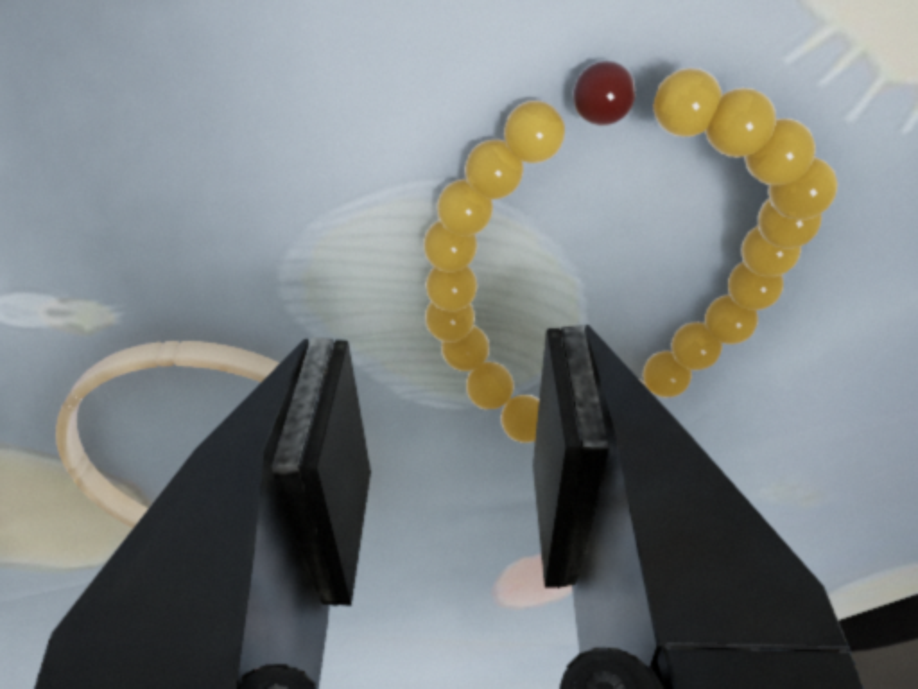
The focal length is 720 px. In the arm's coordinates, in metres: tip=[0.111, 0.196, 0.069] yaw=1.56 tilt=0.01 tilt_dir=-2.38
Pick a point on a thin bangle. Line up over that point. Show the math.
Thin bangle: at (151, 350)
Going straight down, the gripper lands at: (454, 317)
Error right in the image ~ -0.053 m
Error up in the image ~ -0.011 m
Image right, in the arm's axes = (cos(yaw), sin(yaw)) = (cos(1.56), sin(1.56)) = (0.011, 1.000)
Image up, in the arm's axes = (-sin(yaw), cos(yaw)) = (-1.000, 0.011)
Move = error right * image right + error up * image up = -0.053 * (0.011, 1.000) + (-0.011) * (-1.000, 0.011) = (0.010, -0.053) m
New position = tip + move = (0.111, 0.196) + (0.010, -0.053) = (0.121, 0.143) m
Distance to move = sqrt(0.010**2 + (-0.053)**2) = 0.054 m
Lined up already (within 0.02 m)? 0.054 >= 0.02, so no
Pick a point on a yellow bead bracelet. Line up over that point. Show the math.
Yellow bead bracelet: at (676, 104)
Going straight down, the gripper lands at: (454, 317)
Error right in the image ~ 0.028 m
Error up in the image ~ 0.036 m
Image right, in the arm's axes = (cos(yaw), sin(yaw)) = (cos(1.56), sin(1.56)) = (0.011, 1.000)
Image up, in the arm's axes = (-sin(yaw), cos(yaw)) = (-1.000, 0.011)
Move = error right * image right + error up * image up = 0.028 * (0.011, 1.000) + 0.036 * (-1.000, 0.011) = (-0.036, 0.028) m
New position = tip + move = (0.111, 0.196) + (-0.036, 0.028) = (0.075, 0.224) m
Distance to move = sqrt((-0.036)**2 + 0.028**2) = 0.046 m
Lined up already (within 0.02 m)? 0.046 >= 0.02, so no
